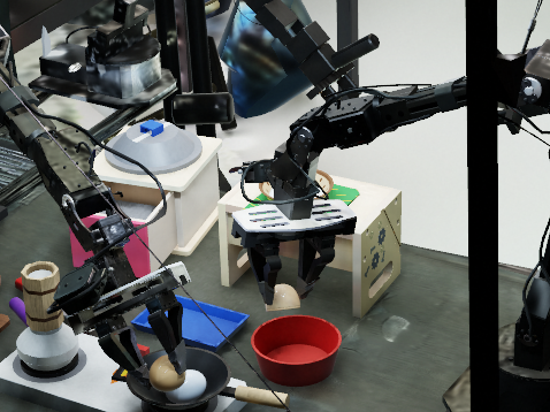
- the red round container grip opening: 10 centimetres
